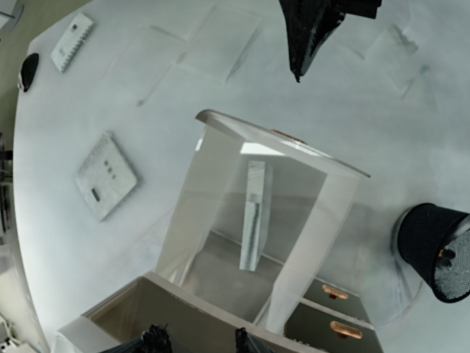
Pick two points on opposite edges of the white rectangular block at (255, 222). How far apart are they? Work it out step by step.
Real size ~ 7.8 cm
Endpoints: (252, 270), (261, 161)
Size in the image = sqrt((261 - 252)**2 + (270 - 161)**2) = 109 px
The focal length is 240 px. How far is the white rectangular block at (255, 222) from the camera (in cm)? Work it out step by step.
Distance from the camera = focal length * real size / size in the image = 240 * 7.8 / 109 = 17.2 cm
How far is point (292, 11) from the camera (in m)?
0.10
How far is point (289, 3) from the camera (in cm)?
10.1
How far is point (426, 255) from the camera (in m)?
0.15
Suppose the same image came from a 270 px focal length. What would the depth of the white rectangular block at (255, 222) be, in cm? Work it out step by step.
Distance from the camera = focal length * real size / size in the image = 270 * 7.8 / 109 = 19.3 cm
